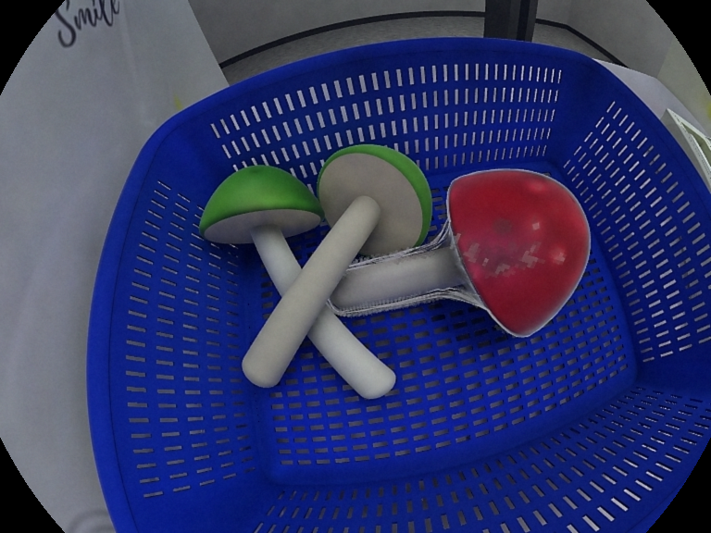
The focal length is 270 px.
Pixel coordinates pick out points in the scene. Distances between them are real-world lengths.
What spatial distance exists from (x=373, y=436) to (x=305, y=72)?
0.677ft

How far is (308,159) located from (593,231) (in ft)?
0.724

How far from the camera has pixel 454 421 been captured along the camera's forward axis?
129 mm

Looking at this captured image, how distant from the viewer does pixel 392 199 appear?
13.5 centimetres

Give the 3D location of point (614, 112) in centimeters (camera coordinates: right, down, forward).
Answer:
(18.0, -10.7, 10.5)

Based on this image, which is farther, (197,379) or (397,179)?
(197,379)

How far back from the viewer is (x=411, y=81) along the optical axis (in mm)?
272

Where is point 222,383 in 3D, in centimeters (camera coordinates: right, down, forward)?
(-7.7, 6.8, 13.4)

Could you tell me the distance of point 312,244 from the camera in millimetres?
200

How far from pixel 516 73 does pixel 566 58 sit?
49mm

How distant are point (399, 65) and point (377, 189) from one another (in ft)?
0.249

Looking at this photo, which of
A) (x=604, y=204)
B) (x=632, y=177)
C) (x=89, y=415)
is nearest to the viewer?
(x=89, y=415)

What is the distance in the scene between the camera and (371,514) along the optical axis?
0.090 m

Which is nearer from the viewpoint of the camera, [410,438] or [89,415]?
[89,415]

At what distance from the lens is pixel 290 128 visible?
5.84 inches

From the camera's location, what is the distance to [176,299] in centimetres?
12.4

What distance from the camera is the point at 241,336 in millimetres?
163

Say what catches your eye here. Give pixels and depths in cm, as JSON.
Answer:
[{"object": "red mushroom", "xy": [487, 238], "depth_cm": 9.6}, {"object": "green mushroom", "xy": [240, 208], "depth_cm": 12.3}, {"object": "blue basket", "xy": [167, 154], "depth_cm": 13.3}]
